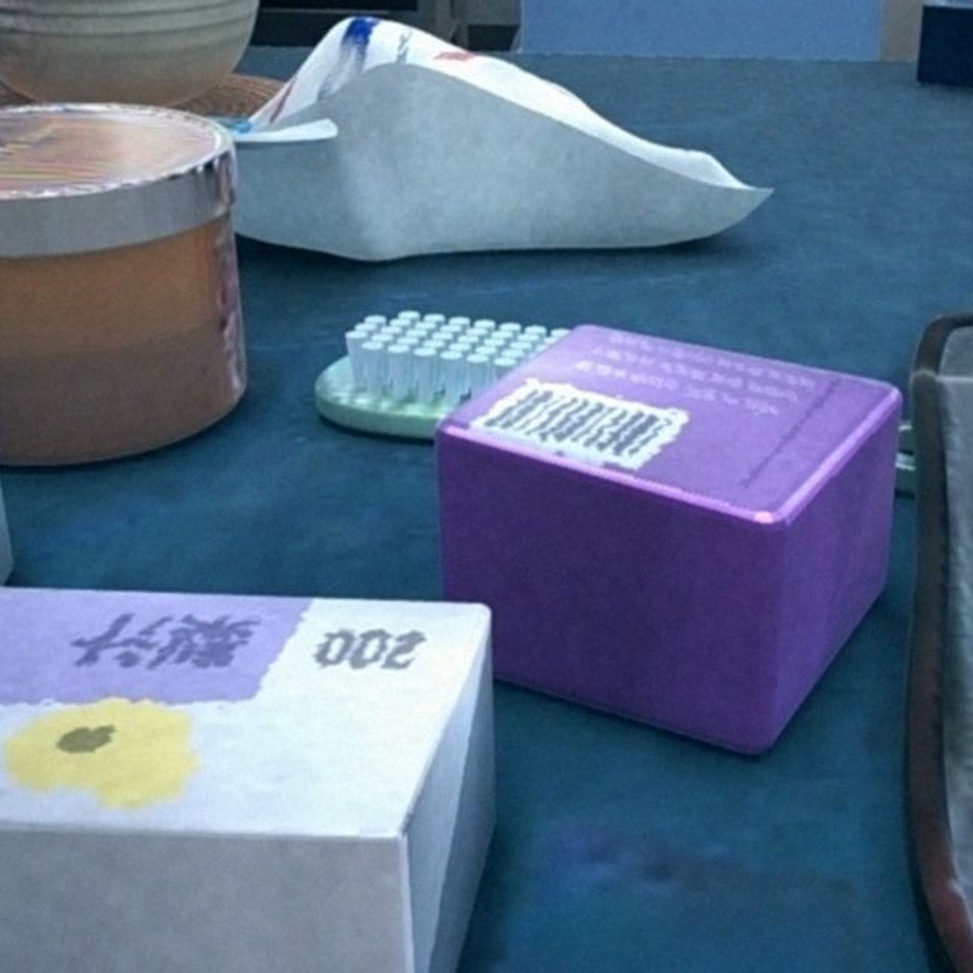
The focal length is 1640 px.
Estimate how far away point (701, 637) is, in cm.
27.1
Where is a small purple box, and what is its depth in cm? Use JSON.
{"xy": [716, 567], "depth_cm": 26.4}
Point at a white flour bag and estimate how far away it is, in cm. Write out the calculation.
Position in the image: (434, 148)
Endpoints: (251, 117), (750, 211)
Size in the image = √((750 - 251)² + (211 - 117)²) = 508 px
Actual size ≈ 16.4 cm
Depth = focal length × actual size / size in the image = 1640 × 16.4 / 508 = 52.9 cm
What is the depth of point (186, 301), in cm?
37.4
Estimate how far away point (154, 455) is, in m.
0.38
